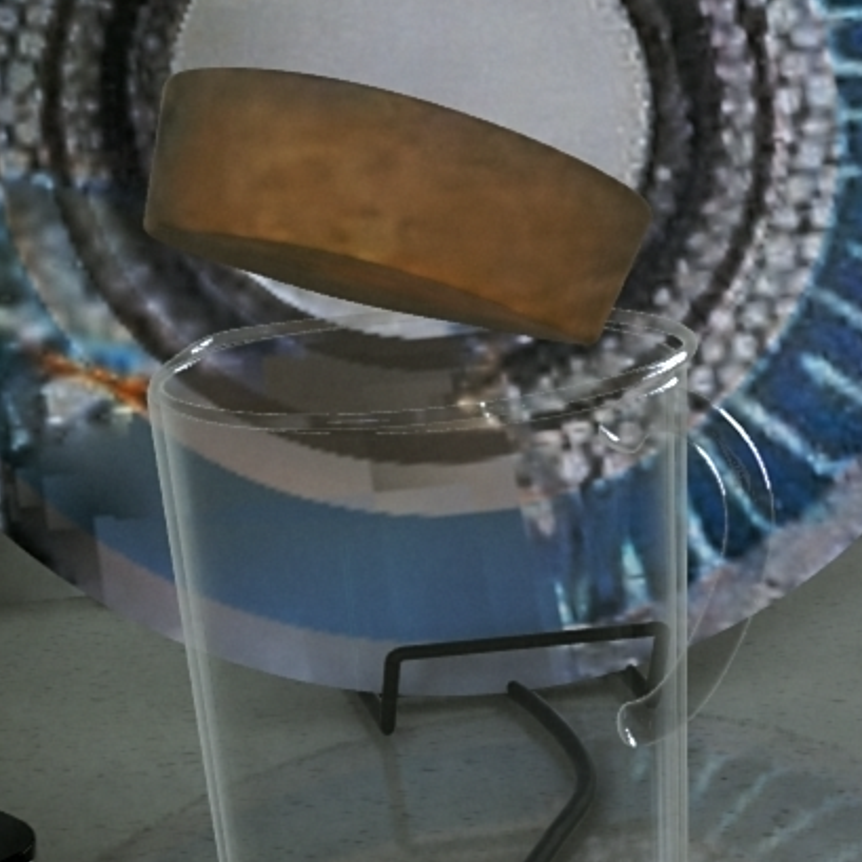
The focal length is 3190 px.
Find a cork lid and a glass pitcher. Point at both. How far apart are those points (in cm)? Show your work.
Cork lid: at (471, 207), depth ≈ 63.5 cm
Glass pitcher: at (445, 846), depth ≈ 67.0 cm
Difference in the image plane ≈ 13.1 cm
Depth difference = 67.0 − 63.5 = 3.5 cm
Distance = √(difference in the image plane² + depth difference²) = √(13.1² + 3.5²) = 13.6 cm
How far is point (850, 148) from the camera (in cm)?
111.7
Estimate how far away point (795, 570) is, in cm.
106.7
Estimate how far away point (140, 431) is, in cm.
108.3
